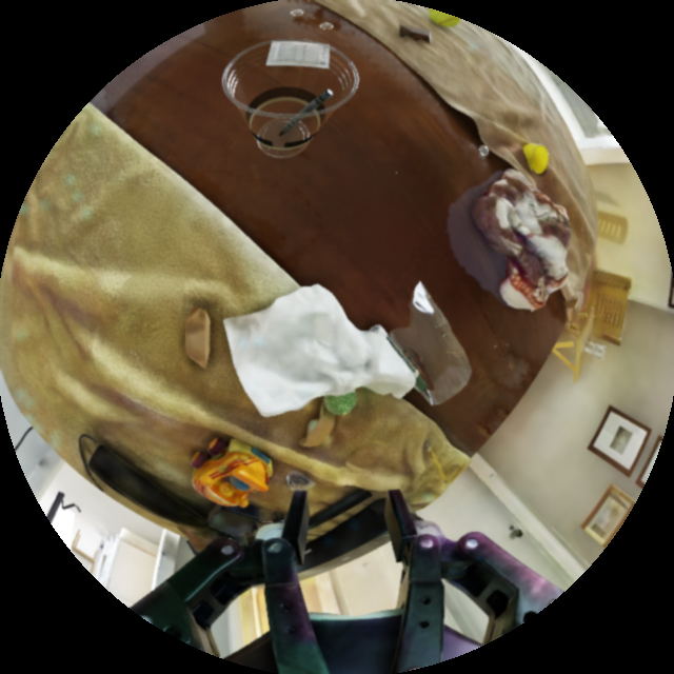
- Euclidean the clear cup near (262, 80)–the curved tan strip near (324, 427): 371 millimetres
- the plastic bag near (435, 373) depth estimate: 269 millimetres
- the spot at pixel (225, 103) camera depth: 151 millimetres
- the curved tan strip near (324, 427) camera distance: 270 millimetres
- depth at the white tissue near (338, 356): 223 millimetres
- lens-to-clear cup near (262, 80) distance: 108 millimetres
- closer one (the spot at pixel (447, 243), the spot at pixel (451, 557)): the spot at pixel (451, 557)
